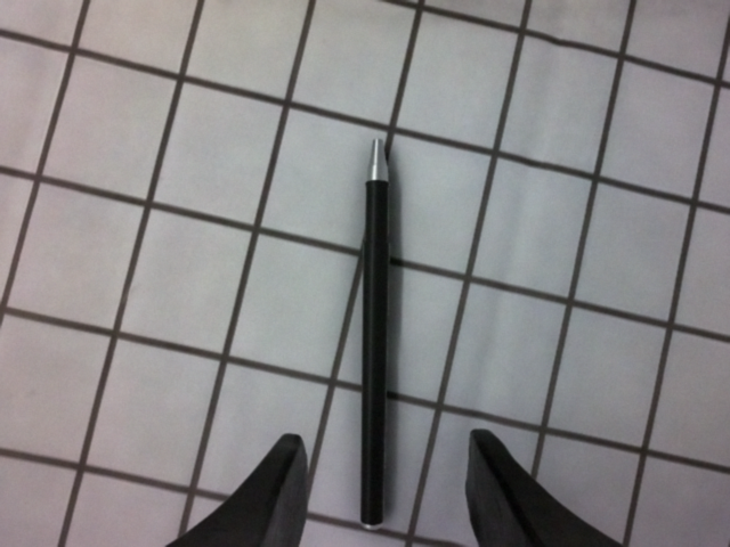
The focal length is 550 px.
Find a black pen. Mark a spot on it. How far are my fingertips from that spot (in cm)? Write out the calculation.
Where the fingertips would meet: pixel (384, 463), depth: about 15.9 cm
Black pen: pixel (372, 465), depth: about 18.7 cm
Ahead = object depth - fingertip depth = 18.7 - 15.9 = 2.8 cm
Right of the fingertips: about -0.3 cm
Down from the fingertips: about 1.0 cm
Total distance = sqrt(ahead^2 + right^2 + down^2) = sqrt(2.8^2 + (-0.3)^2 + 1.0^2) = 3.0 cm
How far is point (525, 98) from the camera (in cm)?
20.4
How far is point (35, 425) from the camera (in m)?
0.191
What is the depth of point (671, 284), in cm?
20.5
